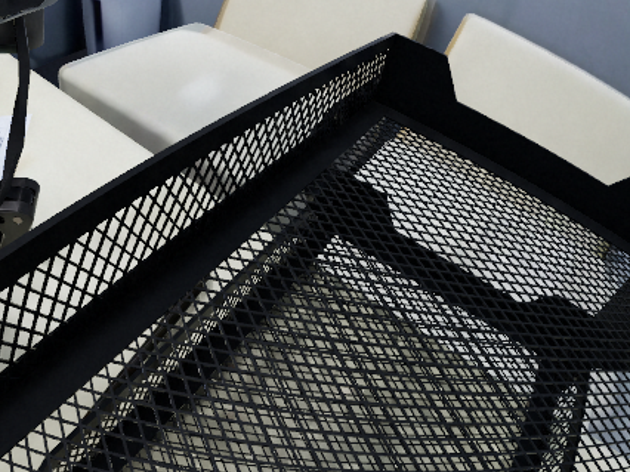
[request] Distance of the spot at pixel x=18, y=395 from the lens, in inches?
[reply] about 4.7 inches
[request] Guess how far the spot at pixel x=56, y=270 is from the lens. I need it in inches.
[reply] about 11.9 inches
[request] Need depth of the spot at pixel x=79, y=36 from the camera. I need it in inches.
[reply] about 72.6 inches
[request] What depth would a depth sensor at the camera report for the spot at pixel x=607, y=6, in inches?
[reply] about 37.6 inches
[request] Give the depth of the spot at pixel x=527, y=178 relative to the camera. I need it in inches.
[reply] about 11.7 inches
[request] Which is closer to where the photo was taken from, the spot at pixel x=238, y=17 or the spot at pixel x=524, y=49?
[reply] the spot at pixel x=524, y=49
